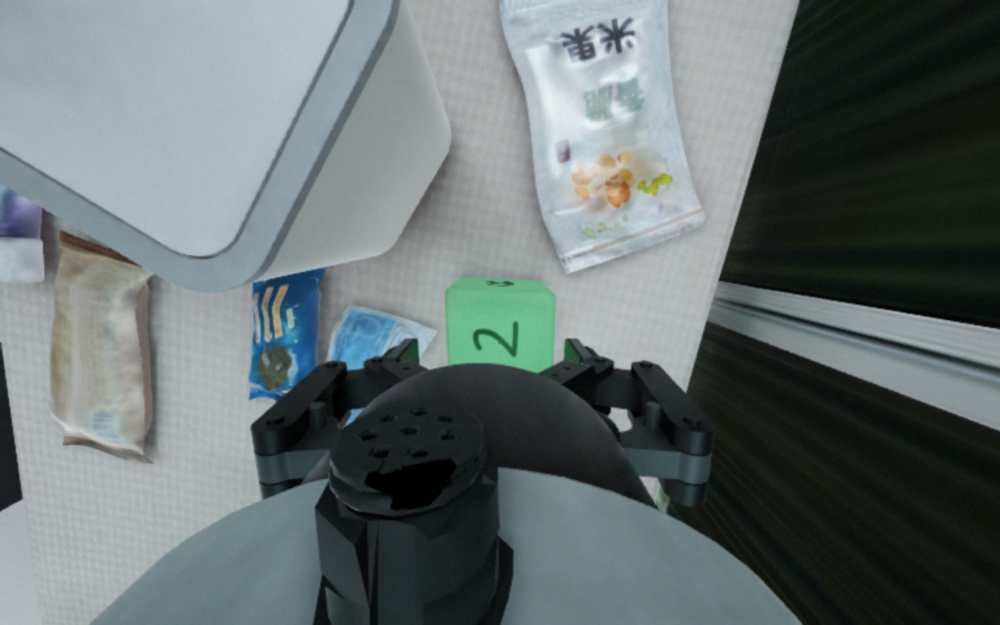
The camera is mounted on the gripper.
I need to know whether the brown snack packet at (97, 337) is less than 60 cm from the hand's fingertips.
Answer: yes
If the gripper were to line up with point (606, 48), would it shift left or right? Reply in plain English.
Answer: Relative to my fingers, point (606, 48) is on my right.
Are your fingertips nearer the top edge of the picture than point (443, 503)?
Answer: Yes.
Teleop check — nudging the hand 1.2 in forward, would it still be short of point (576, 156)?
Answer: yes
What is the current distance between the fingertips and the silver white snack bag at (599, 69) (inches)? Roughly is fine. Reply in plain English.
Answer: The distance from the fingertips to the silver white snack bag at (599, 69) is 8 in.
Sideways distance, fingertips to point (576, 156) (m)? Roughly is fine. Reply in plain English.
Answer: Seen from the wrist camera, point (576, 156) is offset from the fingertips by 0.06 m to the right.
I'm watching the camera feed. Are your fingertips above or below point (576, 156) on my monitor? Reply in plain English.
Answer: The fingertips appear below point (576, 156) in the 2D image.
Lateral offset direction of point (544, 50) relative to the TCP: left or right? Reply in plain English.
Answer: To grasp point (544, 50), the jaws have to slide right.
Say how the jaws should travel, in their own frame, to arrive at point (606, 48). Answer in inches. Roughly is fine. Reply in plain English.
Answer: The fingertips will meet point (606, 48) after a gripper-frame move of 3 in to the right, 8 in up and 3 in forward.
